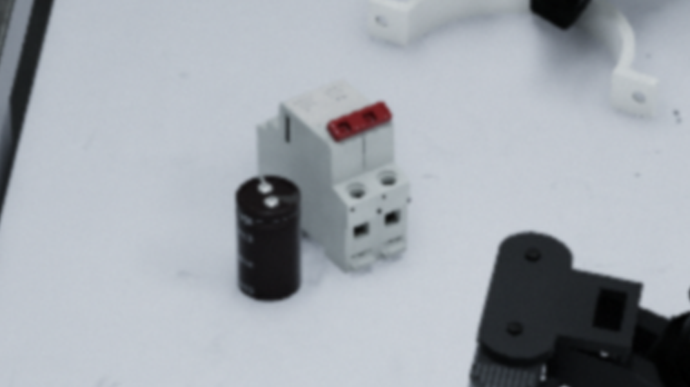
The camera sees pixel x=628, y=354 at a depth of 1.4 m.
Between the dark cylindrical capacitor at x=270, y=225 and pixel x=504, y=354, the distance is 0.3 m.
The distance separating pixel x=628, y=354 and the circuit breaker at x=330, y=150 is roughly 0.3 m.
In this photo, of pixel x=504, y=354 and pixel x=283, y=230, the more distant one is pixel x=283, y=230.
The dark cylindrical capacitor at x=270, y=225 has a depth from the camera of 1.7 m.
